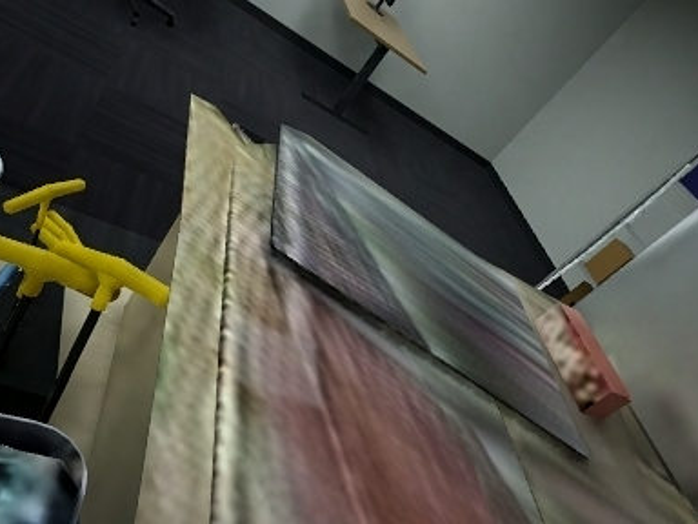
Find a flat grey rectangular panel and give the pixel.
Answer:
(337, 235)

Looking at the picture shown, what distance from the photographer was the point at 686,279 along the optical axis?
0.764m

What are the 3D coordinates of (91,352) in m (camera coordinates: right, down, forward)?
(-0.317, 0.111, 0.667)

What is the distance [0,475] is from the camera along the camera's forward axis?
24.1 cm

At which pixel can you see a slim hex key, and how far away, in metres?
(39, 197), 0.486 metres

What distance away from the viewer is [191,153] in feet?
1.590

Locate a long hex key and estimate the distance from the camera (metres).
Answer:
(119, 268), 0.475 metres

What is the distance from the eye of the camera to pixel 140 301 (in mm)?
653

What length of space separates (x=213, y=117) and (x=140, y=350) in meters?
0.251

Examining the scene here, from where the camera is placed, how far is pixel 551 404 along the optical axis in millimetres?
570

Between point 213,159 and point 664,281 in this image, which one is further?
point 664,281

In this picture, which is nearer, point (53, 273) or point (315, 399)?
point (315, 399)

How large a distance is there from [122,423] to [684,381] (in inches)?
28.05

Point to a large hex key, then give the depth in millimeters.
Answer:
(66, 272), 472 millimeters

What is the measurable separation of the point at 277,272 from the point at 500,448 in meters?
0.252

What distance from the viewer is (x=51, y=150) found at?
214.5cm

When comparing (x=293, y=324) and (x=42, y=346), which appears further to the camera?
(x=42, y=346)

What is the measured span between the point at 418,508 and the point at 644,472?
40.5 centimetres

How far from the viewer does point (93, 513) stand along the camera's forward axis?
0.473m

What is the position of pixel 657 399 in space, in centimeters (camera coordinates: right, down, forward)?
(44.2, 19.7, 73.9)

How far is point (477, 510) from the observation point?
393 mm
